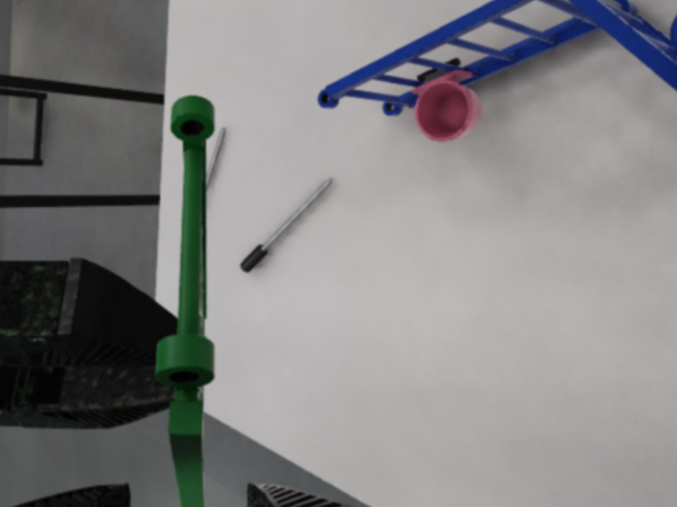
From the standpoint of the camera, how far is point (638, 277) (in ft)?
1.44

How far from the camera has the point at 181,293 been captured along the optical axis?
17.0 cm

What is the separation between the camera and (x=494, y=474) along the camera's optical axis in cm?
51.3

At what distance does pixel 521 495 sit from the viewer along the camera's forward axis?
502 mm

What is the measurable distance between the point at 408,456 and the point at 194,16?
0.51 m

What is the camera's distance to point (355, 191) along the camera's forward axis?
22.29 inches

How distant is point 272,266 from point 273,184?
0.08 m

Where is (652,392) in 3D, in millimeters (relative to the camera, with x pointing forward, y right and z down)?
(443, 186, 82)

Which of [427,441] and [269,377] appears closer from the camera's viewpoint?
[427,441]

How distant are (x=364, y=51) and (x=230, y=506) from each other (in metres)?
1.70

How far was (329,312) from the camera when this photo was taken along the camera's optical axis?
59.8 centimetres

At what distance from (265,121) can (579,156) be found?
299 mm

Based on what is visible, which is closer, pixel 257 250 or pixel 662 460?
pixel 662 460

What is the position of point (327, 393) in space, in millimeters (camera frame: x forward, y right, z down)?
(607, -15, 128)

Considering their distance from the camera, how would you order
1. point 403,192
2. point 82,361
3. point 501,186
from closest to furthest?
point 82,361
point 501,186
point 403,192

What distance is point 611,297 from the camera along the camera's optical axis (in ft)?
1.48

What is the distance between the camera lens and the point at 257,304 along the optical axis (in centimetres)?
65.7
